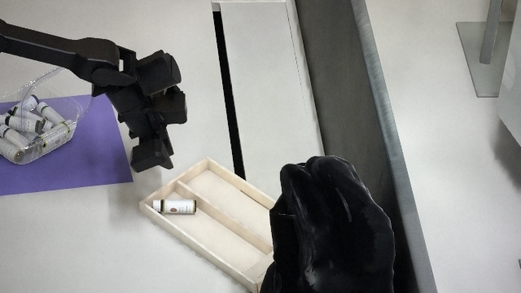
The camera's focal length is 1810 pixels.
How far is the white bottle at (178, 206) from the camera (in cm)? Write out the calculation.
Actual size ≈ 6.4 cm
Opposite edges: (160, 206), (196, 206)
Apparent size = 196 - 160 = 36 px
Distance = focal length × actual size / apparent size = 1810 × 6.4 / 36 = 321.8 cm
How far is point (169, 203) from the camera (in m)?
3.27
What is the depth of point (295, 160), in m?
3.42
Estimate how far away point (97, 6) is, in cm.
373.1
